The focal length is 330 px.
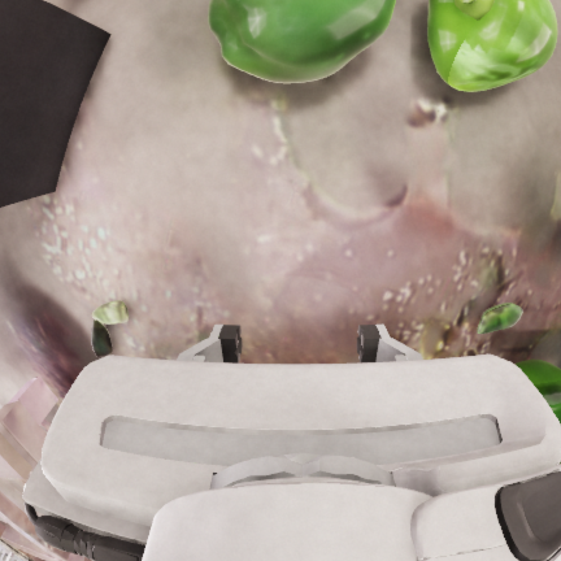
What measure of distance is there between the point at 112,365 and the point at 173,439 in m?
0.052

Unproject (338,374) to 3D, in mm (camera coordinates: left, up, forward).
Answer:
(-23, -37, 125)

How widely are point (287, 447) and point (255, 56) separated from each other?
0.607 ft

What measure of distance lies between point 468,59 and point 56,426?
0.272 metres

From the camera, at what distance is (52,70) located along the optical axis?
150 mm

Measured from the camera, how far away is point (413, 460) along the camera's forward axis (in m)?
0.087

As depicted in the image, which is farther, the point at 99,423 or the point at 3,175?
the point at 3,175

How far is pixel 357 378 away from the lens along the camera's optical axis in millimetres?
122

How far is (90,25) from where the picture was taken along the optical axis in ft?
0.504

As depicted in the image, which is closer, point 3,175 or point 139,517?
point 139,517

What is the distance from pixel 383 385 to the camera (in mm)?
118

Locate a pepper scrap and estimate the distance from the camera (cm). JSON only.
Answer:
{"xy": [498, 317], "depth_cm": 24.5}

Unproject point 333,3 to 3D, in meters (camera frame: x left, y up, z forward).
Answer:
(-0.023, 0.131, 0.114)

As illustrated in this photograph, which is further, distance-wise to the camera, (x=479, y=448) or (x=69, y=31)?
(x=69, y=31)

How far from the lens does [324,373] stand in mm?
126

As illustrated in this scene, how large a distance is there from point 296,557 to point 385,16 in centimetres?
21.2

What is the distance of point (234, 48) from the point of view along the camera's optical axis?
149 millimetres

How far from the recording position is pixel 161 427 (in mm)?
103
